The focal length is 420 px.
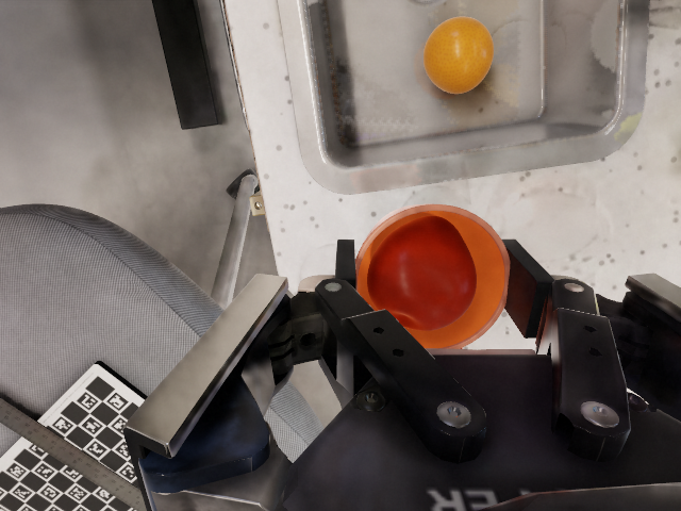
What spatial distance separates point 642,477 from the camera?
6.8 centimetres

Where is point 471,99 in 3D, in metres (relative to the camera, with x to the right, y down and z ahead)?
(0.091, -0.108, 0.287)

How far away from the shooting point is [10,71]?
29.45 inches

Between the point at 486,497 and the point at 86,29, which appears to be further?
the point at 86,29

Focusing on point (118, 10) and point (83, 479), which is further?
point (118, 10)

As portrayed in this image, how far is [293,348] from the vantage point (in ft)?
0.405

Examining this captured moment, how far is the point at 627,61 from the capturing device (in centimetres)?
21.6

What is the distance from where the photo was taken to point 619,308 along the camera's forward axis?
120 mm

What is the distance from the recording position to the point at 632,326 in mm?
114

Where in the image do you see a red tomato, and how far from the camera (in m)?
[443,279], 0.149 m

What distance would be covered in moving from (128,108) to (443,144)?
0.706 metres

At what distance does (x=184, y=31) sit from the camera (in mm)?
692

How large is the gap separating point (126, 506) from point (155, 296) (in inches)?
9.56

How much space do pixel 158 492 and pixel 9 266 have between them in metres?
0.399

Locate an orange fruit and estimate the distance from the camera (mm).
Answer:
[453,47], 241 mm

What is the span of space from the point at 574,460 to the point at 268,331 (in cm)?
7.2

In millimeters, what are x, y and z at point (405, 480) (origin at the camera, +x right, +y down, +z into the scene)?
(11, 37, 67)

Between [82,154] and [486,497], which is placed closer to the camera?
[486,497]

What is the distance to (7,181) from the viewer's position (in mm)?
803

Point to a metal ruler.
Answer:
[123, 491]
